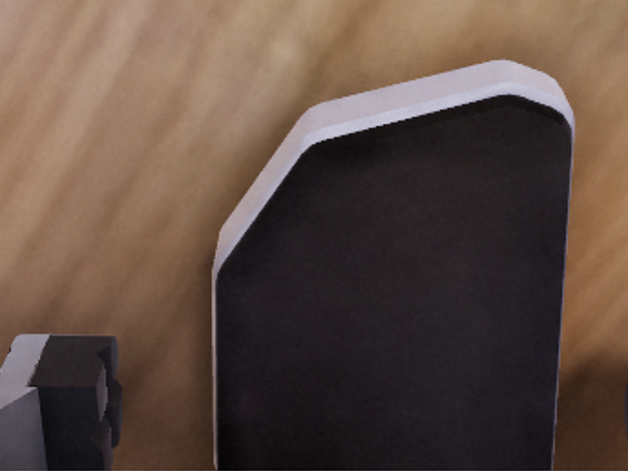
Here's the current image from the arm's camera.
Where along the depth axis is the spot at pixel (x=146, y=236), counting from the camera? Maybe 0.212 metres.
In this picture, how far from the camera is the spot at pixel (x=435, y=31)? That's 0.196 metres.
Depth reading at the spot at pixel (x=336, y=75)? It's roughly 0.199 metres from the lens.
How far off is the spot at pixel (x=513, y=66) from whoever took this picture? Close to 0.183 metres.
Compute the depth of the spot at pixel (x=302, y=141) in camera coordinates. Roughly 0.178 metres.
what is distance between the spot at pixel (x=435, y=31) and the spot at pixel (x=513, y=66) It comes to 0.018 metres.
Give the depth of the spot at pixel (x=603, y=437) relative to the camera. Around 0.228 metres.
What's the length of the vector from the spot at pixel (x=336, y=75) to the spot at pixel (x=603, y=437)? Around 0.084 metres, point to point.
